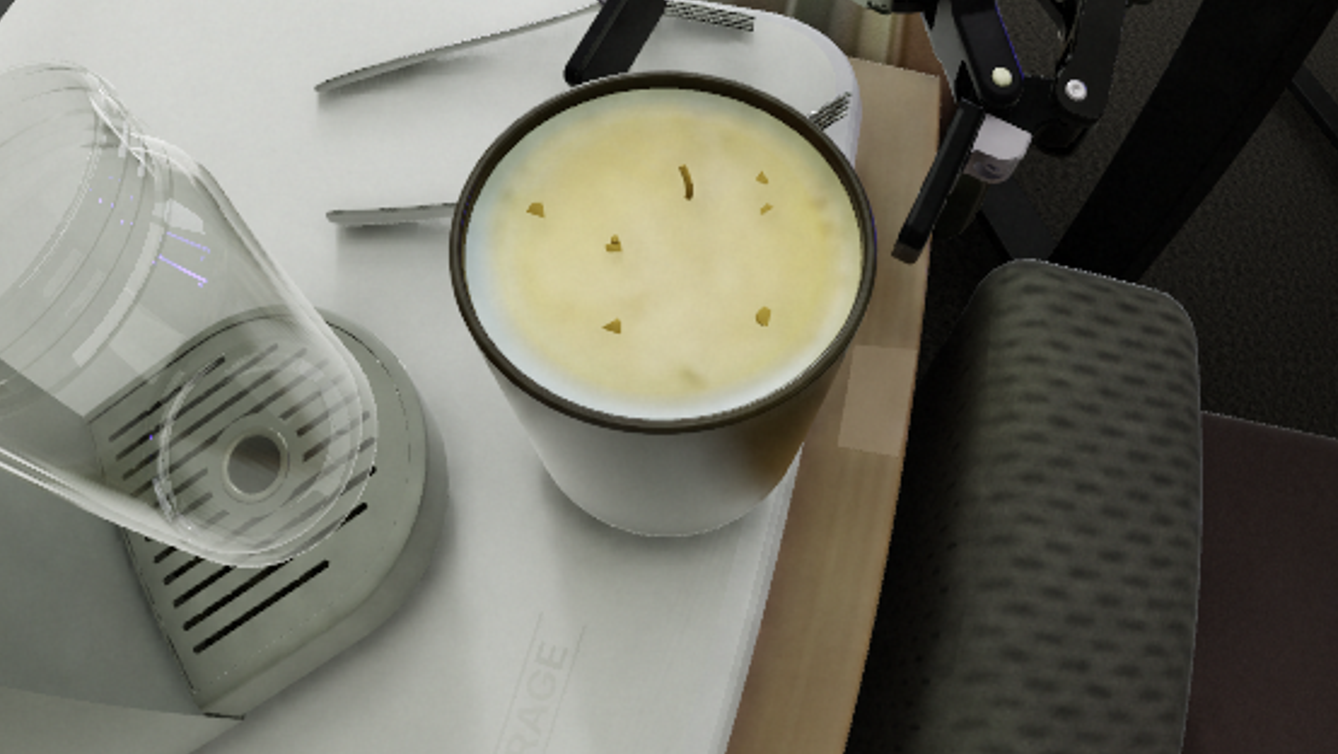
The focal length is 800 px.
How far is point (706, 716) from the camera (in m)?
0.20
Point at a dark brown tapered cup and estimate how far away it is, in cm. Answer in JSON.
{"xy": [609, 312], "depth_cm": 15.9}
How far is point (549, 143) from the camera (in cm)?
18.1
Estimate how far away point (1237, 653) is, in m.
0.37
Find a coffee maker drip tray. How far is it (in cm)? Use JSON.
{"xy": [237, 685], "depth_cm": 17.7}
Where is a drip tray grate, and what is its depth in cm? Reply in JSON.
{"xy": [177, 617], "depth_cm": 18.7}
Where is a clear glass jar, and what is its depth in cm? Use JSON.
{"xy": [73, 230], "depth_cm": 10.1}
